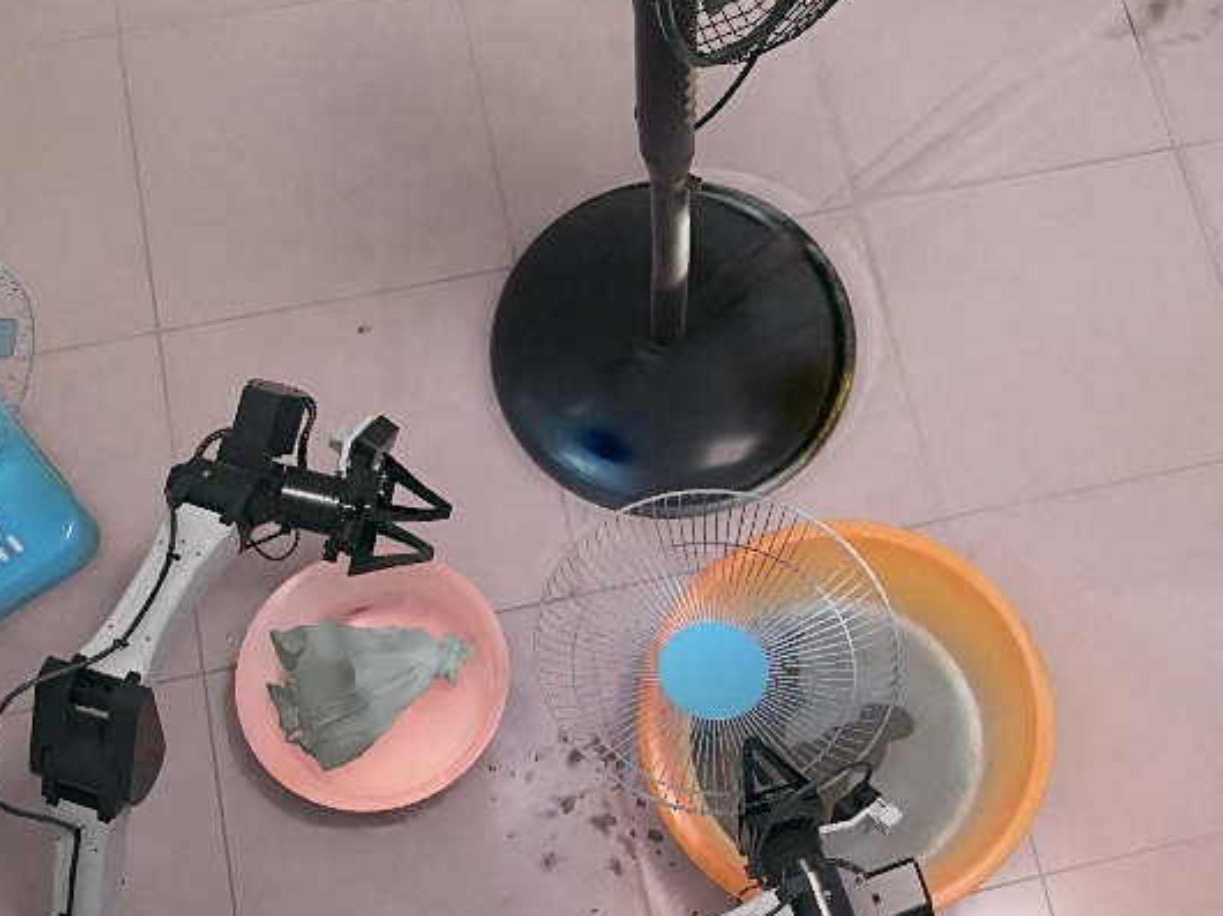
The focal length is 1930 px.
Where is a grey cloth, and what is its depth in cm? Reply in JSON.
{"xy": [372, 684], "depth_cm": 197.4}
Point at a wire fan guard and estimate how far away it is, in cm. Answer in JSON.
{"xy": [693, 672], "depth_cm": 185.0}
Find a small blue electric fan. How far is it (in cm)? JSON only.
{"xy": [5, 534], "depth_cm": 200.3}
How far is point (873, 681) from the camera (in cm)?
203.8
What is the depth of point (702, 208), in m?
2.212
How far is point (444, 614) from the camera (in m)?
2.052
